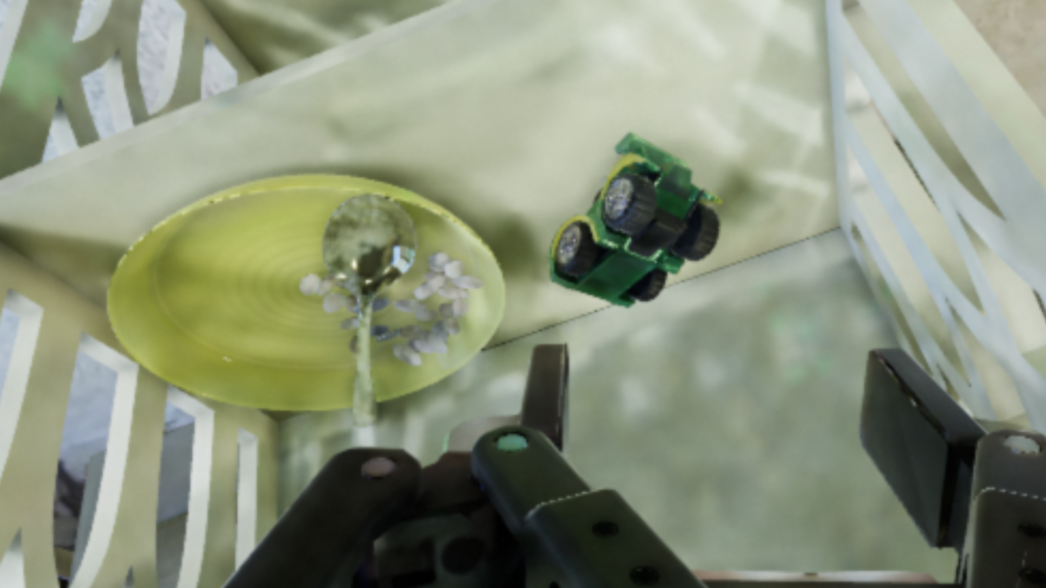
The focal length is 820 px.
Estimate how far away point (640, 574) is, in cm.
8.6
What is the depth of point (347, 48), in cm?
32.5
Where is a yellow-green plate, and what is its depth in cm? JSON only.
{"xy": [277, 353], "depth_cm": 45.6}
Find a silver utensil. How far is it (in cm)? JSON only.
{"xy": [366, 225], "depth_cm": 38.6}
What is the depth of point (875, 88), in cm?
32.1
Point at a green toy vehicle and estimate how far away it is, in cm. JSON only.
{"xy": [619, 240], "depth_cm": 37.8}
